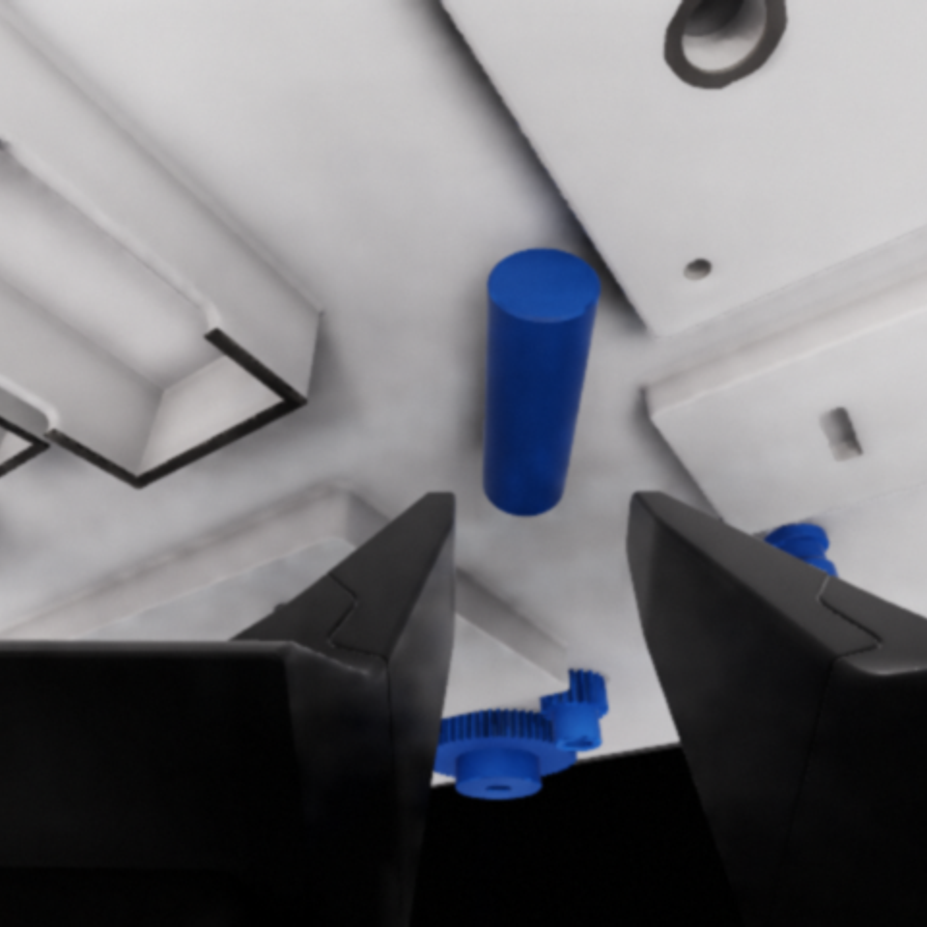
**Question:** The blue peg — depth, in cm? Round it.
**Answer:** 10cm

